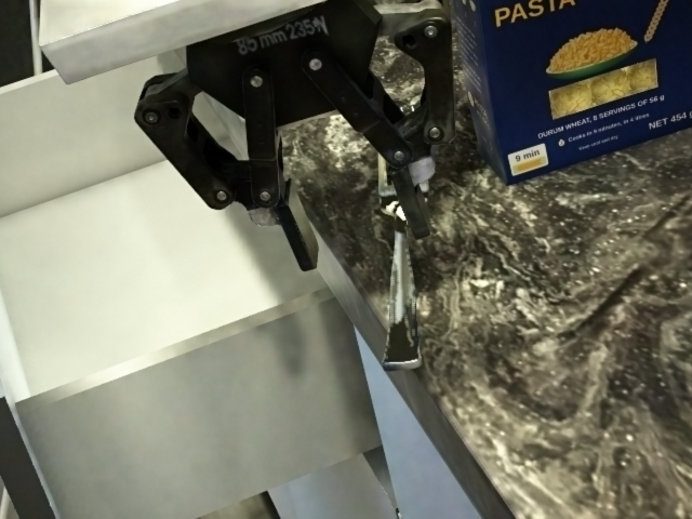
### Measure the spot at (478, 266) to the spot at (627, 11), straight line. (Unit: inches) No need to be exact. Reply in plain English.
The direct distance between the spot at (478, 266) and the spot at (627, 11) works out to 6 in.

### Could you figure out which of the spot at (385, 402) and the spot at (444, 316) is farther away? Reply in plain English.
Comparing how far the spot at (385, 402) and the spot at (444, 316) are from the camera, the farther is the spot at (385, 402).

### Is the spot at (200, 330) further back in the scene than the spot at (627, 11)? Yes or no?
yes

